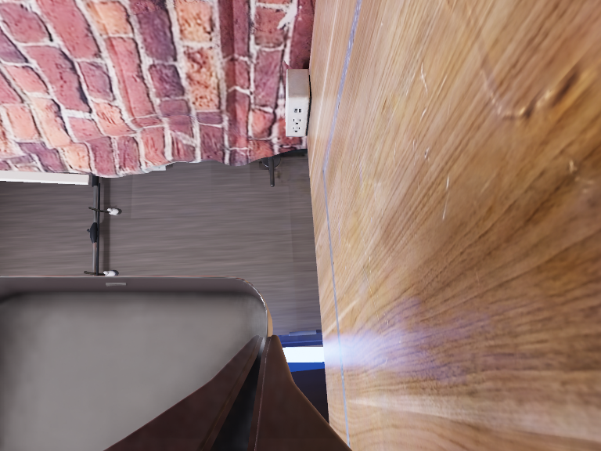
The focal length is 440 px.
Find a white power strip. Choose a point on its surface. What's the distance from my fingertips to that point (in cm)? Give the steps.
Where the fingertips would meet: at (265, 345), depth ≈ 12.3 cm
White power strip: at (297, 81), depth ≈ 85.9 cm
Ahead = object depth - fingertip depth = 85.9 - 12.3 = 73.6 cm
Right of the fingertips ≈ 0.4 cm
Down from the fingertips ≈ -31.5 cm
Straight-line distance = sqrt(ahead^2 + right^2 + down^2) = sqrt(73.6^2 + 0.4^2 + (-31.5)^2) = 80.1 cm
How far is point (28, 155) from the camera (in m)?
1.139
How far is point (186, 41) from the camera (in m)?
0.816
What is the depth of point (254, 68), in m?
0.891
